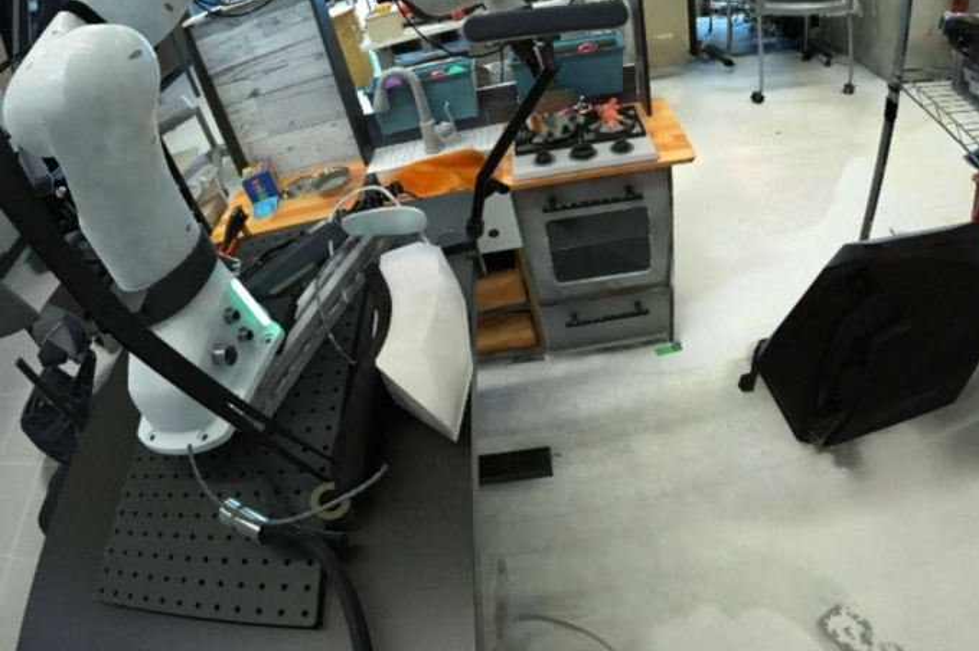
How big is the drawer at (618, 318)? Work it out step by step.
True span ≈ 31.9 cm
Edges: (543, 329), (668, 311)
Span in pixels = √((668 − 543)² + (329 − 311)²) = 126 px
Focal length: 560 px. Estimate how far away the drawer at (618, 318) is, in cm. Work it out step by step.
Depth = focal length × true span / span in pixels = 560 × 31.9 / 126 = 141.8 cm
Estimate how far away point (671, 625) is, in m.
0.94
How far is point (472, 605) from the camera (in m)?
0.41
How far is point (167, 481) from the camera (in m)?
0.51
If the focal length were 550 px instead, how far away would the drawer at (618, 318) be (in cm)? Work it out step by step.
Depth = focal length × true span / span in pixels = 550 × 31.9 / 126 = 139.2 cm
